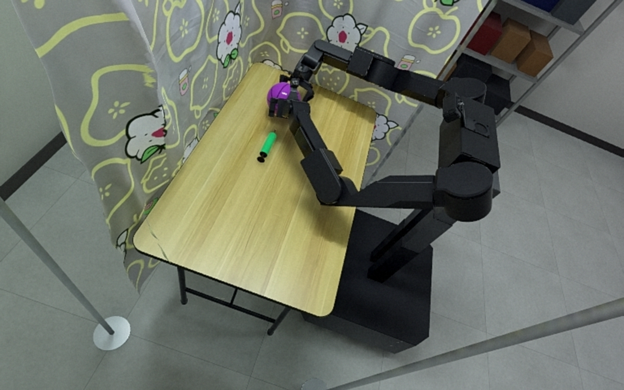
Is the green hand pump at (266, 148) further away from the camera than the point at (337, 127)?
no
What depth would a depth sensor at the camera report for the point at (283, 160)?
1.3 m
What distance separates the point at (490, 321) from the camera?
2.0 m
